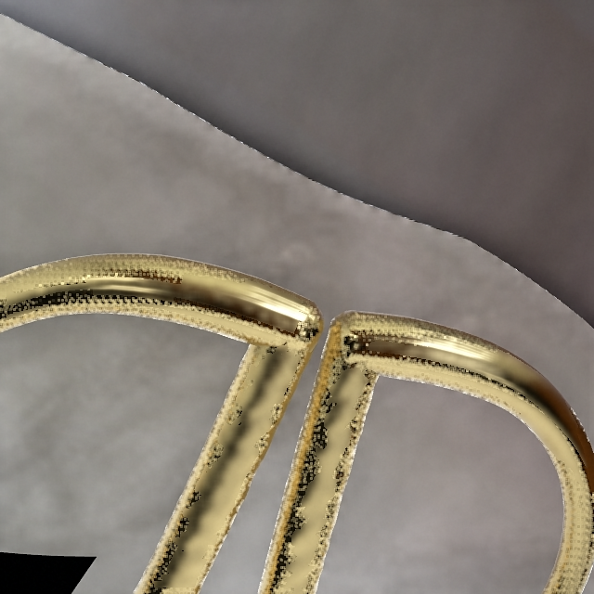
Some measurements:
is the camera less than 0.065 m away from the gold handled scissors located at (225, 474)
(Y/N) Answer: N.
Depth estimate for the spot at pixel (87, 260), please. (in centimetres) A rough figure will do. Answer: 8 cm.
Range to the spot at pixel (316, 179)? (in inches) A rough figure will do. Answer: 5 in.
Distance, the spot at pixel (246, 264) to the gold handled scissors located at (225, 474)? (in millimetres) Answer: 51 mm.
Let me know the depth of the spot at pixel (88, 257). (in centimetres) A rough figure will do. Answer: 8 cm.
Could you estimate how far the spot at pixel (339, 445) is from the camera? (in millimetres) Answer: 86 mm.
